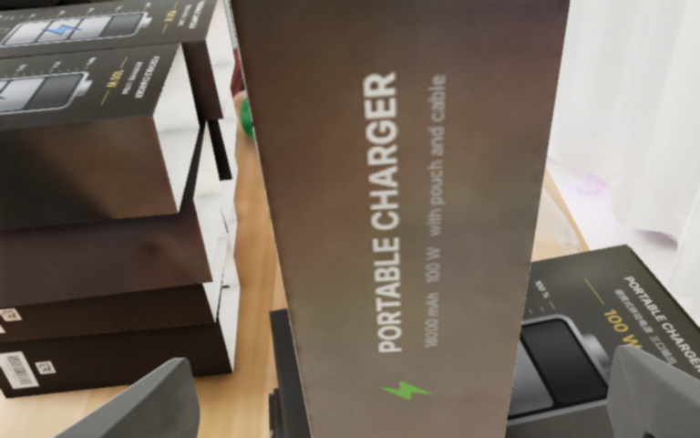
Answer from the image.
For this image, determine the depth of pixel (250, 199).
68.1 centimeters
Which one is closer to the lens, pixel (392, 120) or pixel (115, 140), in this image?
Pixel (392, 120)
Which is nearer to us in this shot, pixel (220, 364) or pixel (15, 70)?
Pixel (15, 70)
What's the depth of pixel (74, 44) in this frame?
41.1 centimeters
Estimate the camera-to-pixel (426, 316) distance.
16.2 centimeters
